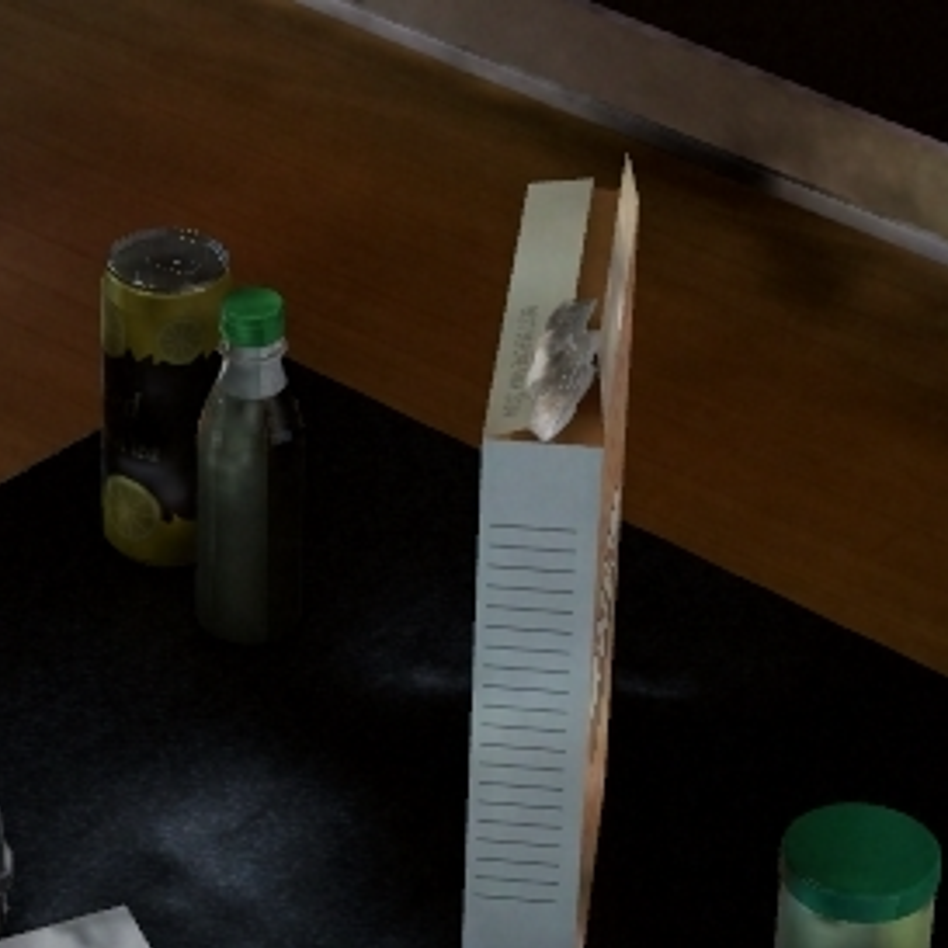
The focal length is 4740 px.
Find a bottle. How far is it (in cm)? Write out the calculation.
Location: (269, 567)
Edge pixels: (198, 465), (305, 468)
Size in pixels = sqrt((305 - 198)^2 + (468 - 465)^2) = 107 px
Actual size: about 4.7 cm
Depth = focal length * actual size / size in pixels = 4740 * 4.7 / 107 = 208.2 cm
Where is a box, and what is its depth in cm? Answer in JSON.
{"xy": [578, 317], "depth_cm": 176.2}
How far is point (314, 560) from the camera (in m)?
2.17
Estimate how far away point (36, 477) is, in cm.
223.2
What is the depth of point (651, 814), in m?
2.01
